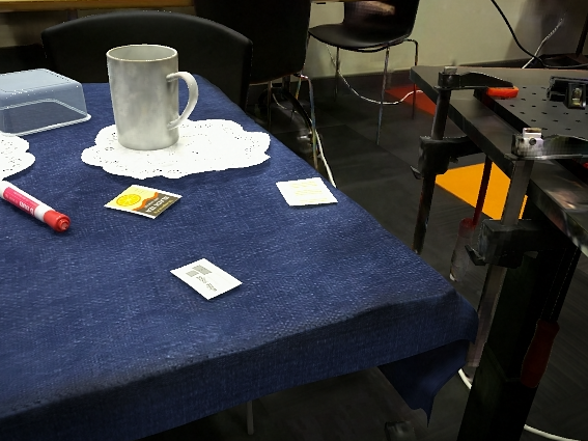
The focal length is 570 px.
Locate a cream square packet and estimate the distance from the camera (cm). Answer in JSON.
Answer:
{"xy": [312, 189], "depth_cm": 68.0}

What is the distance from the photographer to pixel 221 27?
1.28 meters

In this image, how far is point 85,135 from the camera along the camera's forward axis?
32.04 inches

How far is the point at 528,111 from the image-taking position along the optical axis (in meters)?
0.63

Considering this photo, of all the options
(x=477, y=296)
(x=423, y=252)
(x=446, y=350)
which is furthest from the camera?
(x=423, y=252)

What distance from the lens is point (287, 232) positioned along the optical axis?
0.58 metres

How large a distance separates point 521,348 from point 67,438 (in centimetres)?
51.3

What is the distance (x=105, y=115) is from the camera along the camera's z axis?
891mm

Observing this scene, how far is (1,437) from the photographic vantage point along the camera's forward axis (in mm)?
379

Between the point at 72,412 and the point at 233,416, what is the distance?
0.97 m

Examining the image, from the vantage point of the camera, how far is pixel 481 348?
0.58 metres

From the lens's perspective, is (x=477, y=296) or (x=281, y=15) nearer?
(x=477, y=296)

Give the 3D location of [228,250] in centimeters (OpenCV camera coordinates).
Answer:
(-6.4, 3.0, 55.7)

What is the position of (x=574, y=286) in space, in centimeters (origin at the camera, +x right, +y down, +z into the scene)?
(91.0, 21.6, 186.3)

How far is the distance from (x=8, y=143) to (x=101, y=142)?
0.396 ft

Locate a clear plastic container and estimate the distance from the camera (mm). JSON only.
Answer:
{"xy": [6, 111], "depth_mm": 770}

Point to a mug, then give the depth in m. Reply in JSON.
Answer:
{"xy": [150, 74], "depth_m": 0.711}

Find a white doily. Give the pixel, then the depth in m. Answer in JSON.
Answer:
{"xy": [234, 153], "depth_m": 0.769}

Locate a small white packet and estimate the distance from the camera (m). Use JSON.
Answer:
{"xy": [200, 275], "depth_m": 0.512}

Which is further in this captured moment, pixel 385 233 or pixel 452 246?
pixel 452 246

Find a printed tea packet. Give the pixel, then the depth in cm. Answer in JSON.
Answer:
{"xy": [151, 197], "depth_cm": 63.9}

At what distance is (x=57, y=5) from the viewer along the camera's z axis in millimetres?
1797

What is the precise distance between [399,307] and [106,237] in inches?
11.73
